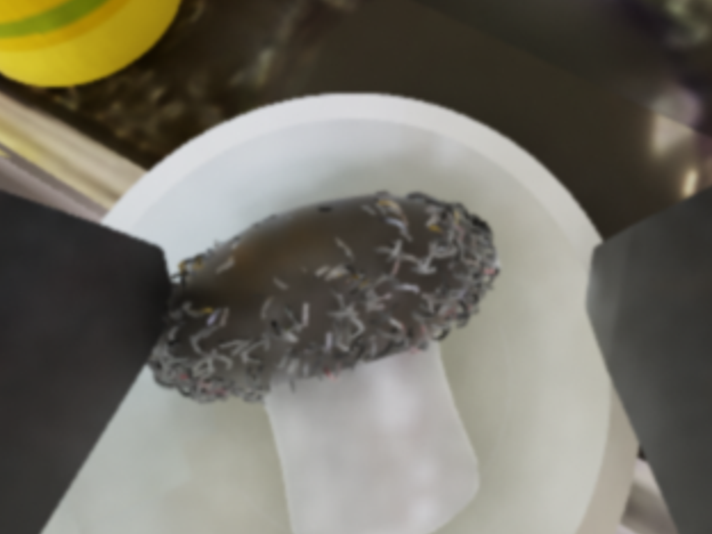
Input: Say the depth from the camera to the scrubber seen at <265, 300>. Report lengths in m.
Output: around 0.092 meters
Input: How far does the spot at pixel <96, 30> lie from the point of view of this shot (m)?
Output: around 0.149 meters
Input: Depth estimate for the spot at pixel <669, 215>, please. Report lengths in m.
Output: around 0.065 meters
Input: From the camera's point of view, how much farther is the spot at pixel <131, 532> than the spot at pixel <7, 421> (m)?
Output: around 0.044 meters
